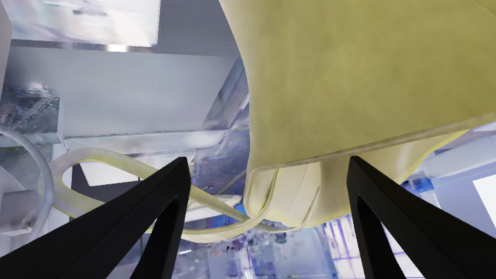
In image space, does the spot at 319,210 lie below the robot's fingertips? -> yes
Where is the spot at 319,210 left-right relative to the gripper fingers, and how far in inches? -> right 2.2 in
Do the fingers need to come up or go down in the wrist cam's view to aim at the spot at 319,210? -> down
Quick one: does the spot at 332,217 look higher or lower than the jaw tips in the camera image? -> lower
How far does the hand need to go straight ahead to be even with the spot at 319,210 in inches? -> around 6.2 in
